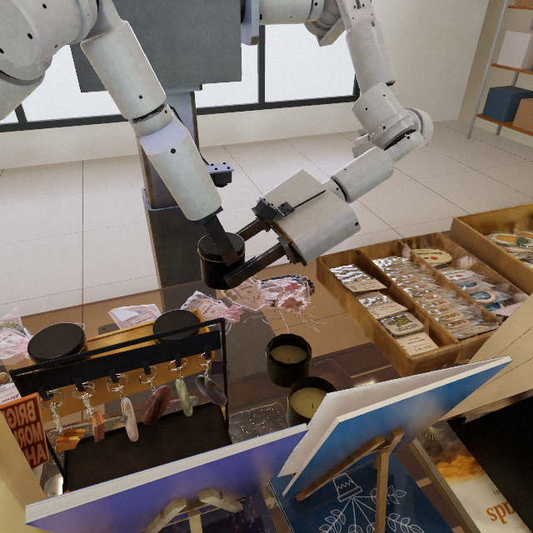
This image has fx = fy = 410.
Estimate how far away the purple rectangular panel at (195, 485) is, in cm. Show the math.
Real span ≈ 15.5 cm
Opposite edges: (45, 530), (286, 459)
Span in pixels = √((286 − 45)² + (530 − 459)²) = 251 px
Distance from the camera = focal length × real span / span in pixels = 410 × 15.5 / 251 = 25.3 cm
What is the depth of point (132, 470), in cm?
47.4
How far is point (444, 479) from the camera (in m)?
0.442
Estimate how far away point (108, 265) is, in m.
2.287
